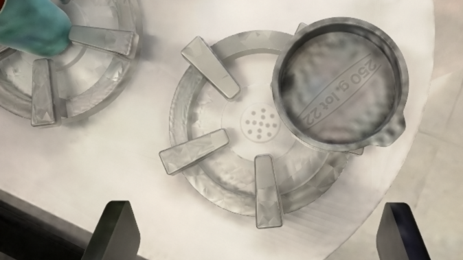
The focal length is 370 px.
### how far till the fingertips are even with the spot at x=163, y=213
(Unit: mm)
92

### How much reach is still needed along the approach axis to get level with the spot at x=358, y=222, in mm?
80

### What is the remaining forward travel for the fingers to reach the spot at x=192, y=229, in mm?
83

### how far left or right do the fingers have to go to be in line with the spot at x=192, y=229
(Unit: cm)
left by 5.1

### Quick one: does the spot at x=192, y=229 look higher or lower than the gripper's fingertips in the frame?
lower

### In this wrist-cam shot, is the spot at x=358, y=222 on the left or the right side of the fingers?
right

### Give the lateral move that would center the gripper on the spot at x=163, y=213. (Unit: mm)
left by 73

